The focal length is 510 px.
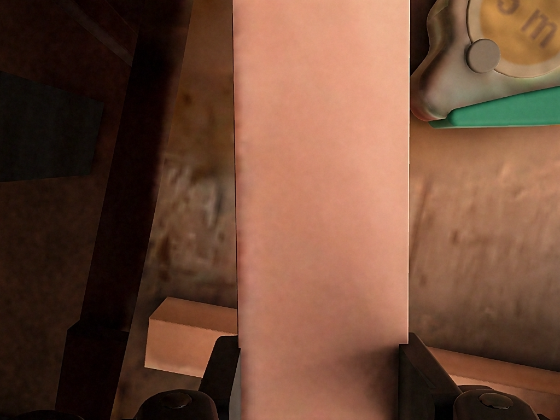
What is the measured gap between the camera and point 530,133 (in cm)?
21.3

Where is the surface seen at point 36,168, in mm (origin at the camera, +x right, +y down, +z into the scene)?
(-344, -58, 716)

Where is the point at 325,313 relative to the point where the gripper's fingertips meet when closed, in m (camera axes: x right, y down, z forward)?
(0.001, -0.017, -0.013)

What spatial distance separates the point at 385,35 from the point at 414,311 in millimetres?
141

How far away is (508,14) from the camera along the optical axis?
0.176m

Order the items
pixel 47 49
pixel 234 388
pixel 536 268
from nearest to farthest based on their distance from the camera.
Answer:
pixel 234 388
pixel 536 268
pixel 47 49

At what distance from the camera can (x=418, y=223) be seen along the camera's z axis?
0.711 feet

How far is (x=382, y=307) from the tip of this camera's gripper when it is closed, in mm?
27

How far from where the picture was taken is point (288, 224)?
113mm

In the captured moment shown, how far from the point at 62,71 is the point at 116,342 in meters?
0.792

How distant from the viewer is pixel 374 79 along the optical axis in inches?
4.38

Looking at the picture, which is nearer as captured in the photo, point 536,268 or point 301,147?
point 301,147

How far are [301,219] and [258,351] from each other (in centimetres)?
3.1

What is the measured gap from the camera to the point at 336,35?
0.111m

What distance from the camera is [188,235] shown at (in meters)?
0.218

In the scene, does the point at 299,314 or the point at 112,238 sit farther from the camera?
the point at 112,238

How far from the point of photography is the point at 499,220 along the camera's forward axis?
0.710 ft

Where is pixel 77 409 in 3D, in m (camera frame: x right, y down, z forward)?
(-0.104, 0.103, 0.262)

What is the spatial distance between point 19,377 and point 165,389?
0.883 metres

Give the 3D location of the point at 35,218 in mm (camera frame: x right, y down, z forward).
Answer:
(-451, 16, 936)

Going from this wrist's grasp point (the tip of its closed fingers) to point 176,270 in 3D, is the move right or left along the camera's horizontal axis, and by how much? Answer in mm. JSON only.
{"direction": "left", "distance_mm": 54}

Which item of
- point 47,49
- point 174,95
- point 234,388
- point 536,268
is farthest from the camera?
point 47,49

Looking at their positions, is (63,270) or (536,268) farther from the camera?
(63,270)

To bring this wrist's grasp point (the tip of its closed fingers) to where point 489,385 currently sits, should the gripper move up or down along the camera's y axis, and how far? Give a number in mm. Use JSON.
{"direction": "down", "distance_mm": 27}

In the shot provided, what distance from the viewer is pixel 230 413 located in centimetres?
9.0

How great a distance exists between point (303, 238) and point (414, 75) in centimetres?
11.3

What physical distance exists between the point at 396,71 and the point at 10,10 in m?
0.996
